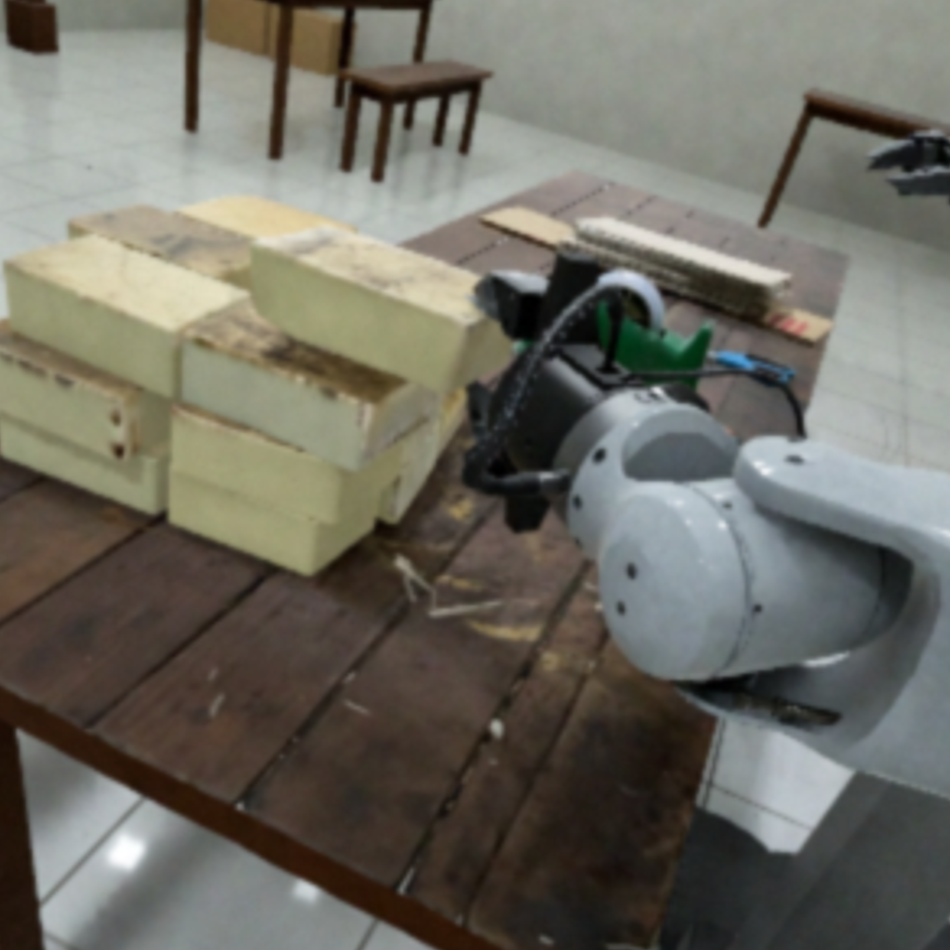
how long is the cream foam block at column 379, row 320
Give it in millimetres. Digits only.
165

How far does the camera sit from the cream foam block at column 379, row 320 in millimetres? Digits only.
510

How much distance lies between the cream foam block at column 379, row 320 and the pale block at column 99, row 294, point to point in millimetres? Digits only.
205

